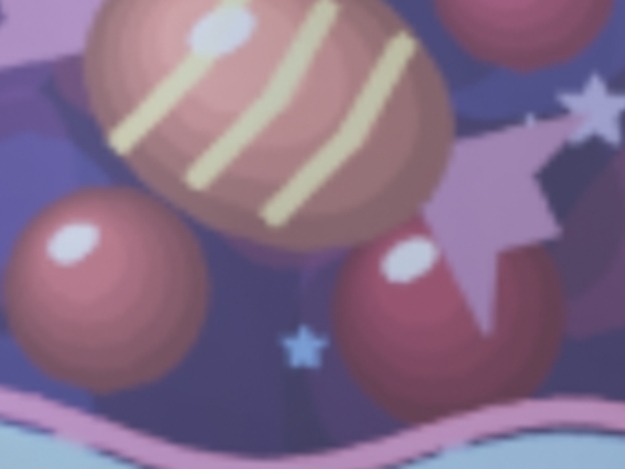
**From where this photo was taken, how far away is pixel column 79, row 95 (m)? Number only.**
0.10

**Distance of pixel column 163, row 365 relative to pixel column 21, row 458 (m)? Number only.**
0.01

**Is pixel column 193, row 439 less than 0.23 metres from the camera?**
Yes.

